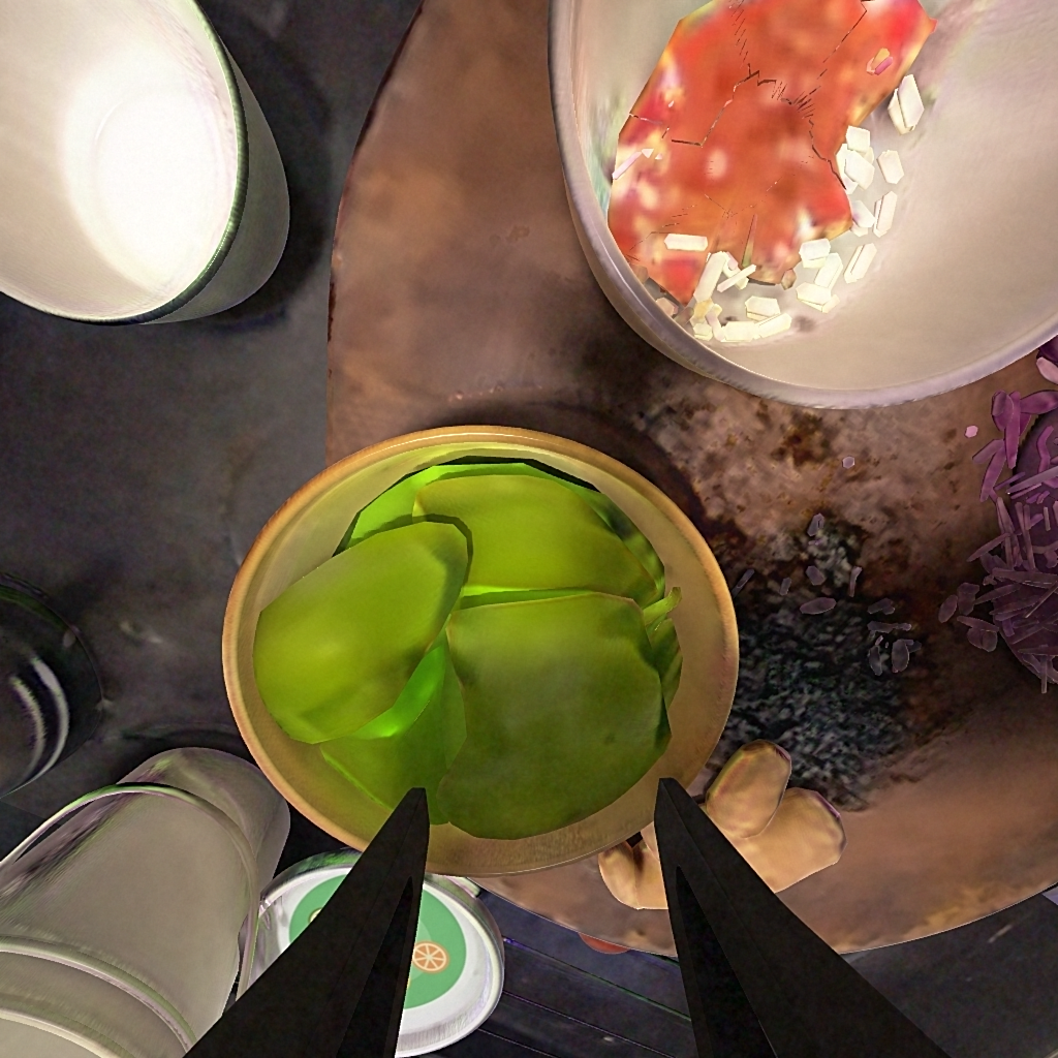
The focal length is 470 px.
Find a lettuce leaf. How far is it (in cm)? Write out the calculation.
Location: (564, 736)
Edges: (466, 726), (665, 703)
Apparent span = √((665 − 466)² + (726 − 703)²) = 200 px
Real span ≈ 4.8 cm
Depth = focal length × real span / apparent span = 470 × 4.8 / 200 = 11.3 cm
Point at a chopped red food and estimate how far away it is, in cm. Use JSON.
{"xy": [754, 136], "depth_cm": 10.9}
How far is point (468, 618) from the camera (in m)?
0.10
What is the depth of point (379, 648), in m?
0.11
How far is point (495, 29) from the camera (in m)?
0.12
